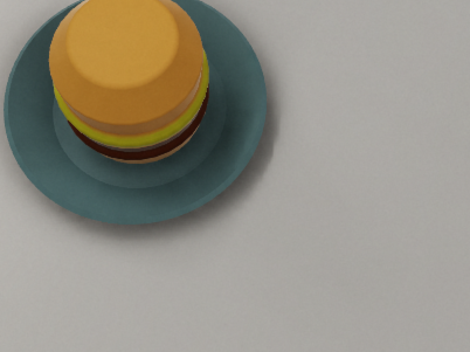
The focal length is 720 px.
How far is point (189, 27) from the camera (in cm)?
24.3
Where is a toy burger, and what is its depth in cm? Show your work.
Location: (113, 104)
Opposite edges: (54, 91), (207, 60)
Size in the image = sqrt((207 - 54)^2 + (91 - 60)^2) = 156 px
True size: about 5.0 cm
Distance = focal length * true size / size in the image = 720 * 5.0 / 156 = 23.1 cm
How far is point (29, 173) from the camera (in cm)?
25.9
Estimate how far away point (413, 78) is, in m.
0.31
